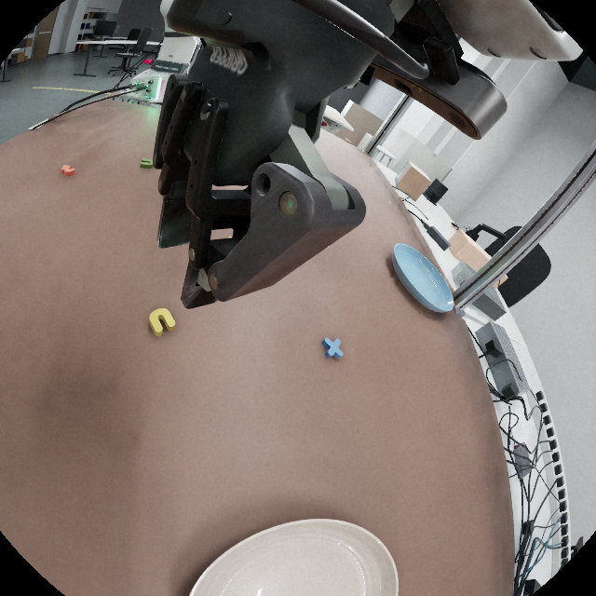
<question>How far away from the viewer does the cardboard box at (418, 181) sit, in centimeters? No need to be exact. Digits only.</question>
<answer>110</answer>
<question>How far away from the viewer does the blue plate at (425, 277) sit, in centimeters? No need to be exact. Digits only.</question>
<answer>60</answer>
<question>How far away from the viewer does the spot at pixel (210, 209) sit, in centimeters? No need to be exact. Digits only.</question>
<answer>9</answer>
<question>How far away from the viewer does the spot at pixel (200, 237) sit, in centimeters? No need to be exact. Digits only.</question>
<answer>9</answer>
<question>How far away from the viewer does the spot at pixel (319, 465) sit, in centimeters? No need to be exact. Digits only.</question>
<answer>22</answer>
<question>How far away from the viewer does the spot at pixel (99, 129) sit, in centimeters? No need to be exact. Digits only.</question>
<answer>38</answer>
